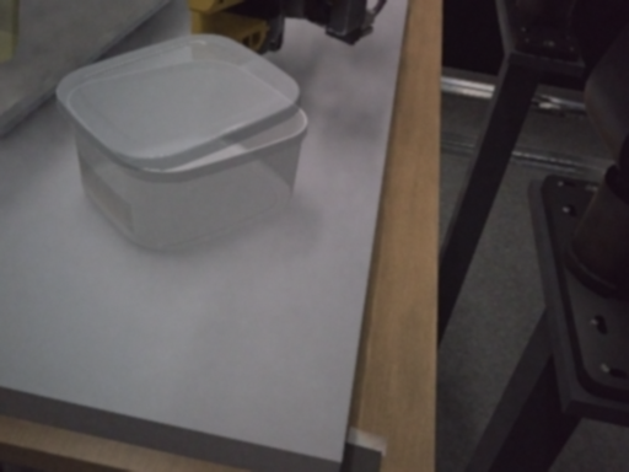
Prompt: What's the z-distance of the spot at (412, 150) from the camera?
Response: roughly 0.552 meters

Prompt: From the camera's point of view, which is nearer: the spot at (543, 63) or the spot at (539, 343)?
Response: the spot at (539, 343)

Prompt: Compare the depth of the spot at (429, 312) and the spot at (16, 47). Which is farther?
Response: the spot at (16, 47)

Prompt: Which one is closer to the lens, the spot at (571, 0) or the spot at (526, 309), in this image?
Response: the spot at (571, 0)

